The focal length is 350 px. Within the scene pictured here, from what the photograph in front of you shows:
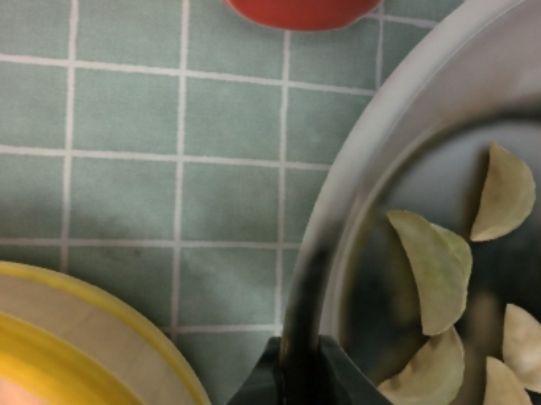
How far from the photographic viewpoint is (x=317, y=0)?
14.2cm

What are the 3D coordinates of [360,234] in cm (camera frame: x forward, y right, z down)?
(16.4, 4.2, 1.5)

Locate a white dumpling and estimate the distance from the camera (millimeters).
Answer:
(532,343), 153 millimeters

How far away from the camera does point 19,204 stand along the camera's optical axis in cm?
15.7

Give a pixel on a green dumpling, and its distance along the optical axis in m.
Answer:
(433,272), 0.149 m

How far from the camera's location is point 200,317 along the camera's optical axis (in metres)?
0.165

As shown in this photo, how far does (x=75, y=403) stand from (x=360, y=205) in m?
0.123

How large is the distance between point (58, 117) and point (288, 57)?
10.7cm

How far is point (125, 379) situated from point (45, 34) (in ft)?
0.479

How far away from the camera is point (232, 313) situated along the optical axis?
6.54 inches

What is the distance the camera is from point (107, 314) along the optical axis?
0.143 m

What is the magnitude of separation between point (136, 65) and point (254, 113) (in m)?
0.057

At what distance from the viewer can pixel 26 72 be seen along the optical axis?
157 mm

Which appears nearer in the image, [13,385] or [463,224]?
[13,385]

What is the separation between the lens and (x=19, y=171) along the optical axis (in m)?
0.156

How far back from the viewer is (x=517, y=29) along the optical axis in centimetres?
13.1

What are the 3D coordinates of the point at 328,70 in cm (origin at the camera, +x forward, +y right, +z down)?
(17.2, 2.9, -6.5)

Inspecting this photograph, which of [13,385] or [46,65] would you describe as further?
[46,65]

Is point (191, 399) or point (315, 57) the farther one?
point (315, 57)
